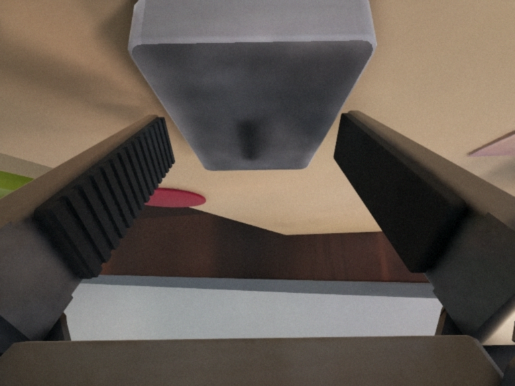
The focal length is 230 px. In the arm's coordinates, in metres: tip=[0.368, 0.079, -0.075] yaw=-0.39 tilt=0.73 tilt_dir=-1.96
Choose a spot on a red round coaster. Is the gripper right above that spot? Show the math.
Red round coaster: at (164, 199)
Spot straight below the gripper: (253, 117)
Offset right in the image ~ -0.108 m
Offset up in the image ~ -0.159 m
Image right, in the arm's axes = (cos(yaw), sin(yaw)) = (cos(-0.39), sin(-0.39)) = (0.925, -0.380)
Image up, in the arm's axes = (-sin(yaw), cos(yaw)) = (0.380, 0.925)
Move = offset right * image right + offset up * image up = -0.108 * (0.925, -0.380) + (-0.159) * (0.380, 0.925) = (-0.160, -0.106) m
Goal = tip + move = (0.368, 0.079) + (-0.160, -0.106) = (0.208, -0.027) m
Distance to move = sqrt((-0.160)**2 + (-0.106)**2) = 0.192 m
Lined up (within 0.02 m)? 0.192 >= 0.02, so no
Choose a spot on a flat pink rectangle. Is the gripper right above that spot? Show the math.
Flat pink rectangle: at (499, 145)
Spot straight below the gripper: (253, 117)
Offset right in the image ~ 0.154 m
Offset up in the image ~ -0.034 m
Image right, in the arm's axes = (cos(yaw), sin(yaw)) = (cos(-0.39), sin(-0.39)) = (0.925, -0.380)
Image up, in the arm's axes = (-sin(yaw), cos(yaw)) = (0.380, 0.925)
Move = offset right * image right + offset up * image up = 0.154 * (0.925, -0.380) + (-0.034) * (0.380, 0.925) = (0.130, -0.090) m
Goal = tip + move = (0.368, 0.079) + (0.130, -0.090) = (0.498, -0.011) m
Distance to move = sqrt(0.130**2 + (-0.090)**2) = 0.158 m
Lined up (within 0.02 m)? 0.158 >= 0.02, so no
